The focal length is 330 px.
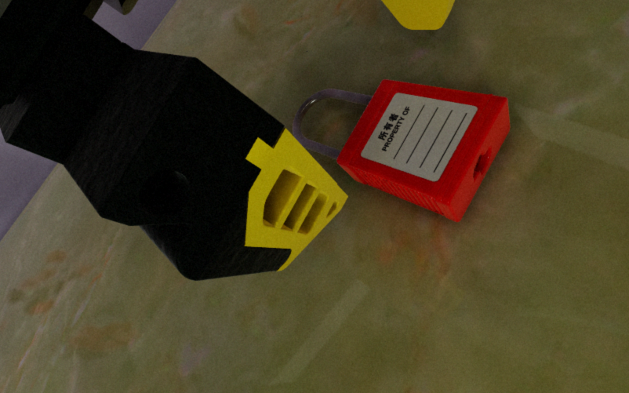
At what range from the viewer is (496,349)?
0.097 meters

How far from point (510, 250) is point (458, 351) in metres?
0.035

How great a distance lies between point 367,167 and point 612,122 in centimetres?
7.4

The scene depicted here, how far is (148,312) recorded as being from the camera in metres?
0.180

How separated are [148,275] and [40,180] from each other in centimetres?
29.7

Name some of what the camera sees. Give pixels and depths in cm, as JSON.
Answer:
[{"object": "red padlock", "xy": [396, 158], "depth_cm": 11.3}]

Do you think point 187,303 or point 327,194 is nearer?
point 327,194

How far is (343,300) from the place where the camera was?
0.125 meters

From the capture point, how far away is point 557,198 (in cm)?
10.3

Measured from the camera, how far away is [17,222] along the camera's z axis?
34.2cm

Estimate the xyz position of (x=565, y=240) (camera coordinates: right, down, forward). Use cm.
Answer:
(7.2, 1.3, 9.8)

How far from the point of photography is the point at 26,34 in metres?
0.041

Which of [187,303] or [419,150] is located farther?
[187,303]

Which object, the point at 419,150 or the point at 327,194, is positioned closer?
the point at 327,194

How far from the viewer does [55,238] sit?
0.912 feet

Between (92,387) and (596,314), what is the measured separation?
0.233m

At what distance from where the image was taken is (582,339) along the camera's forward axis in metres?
0.089

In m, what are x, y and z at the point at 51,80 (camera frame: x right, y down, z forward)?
(-0.035, -0.015, 0.042)
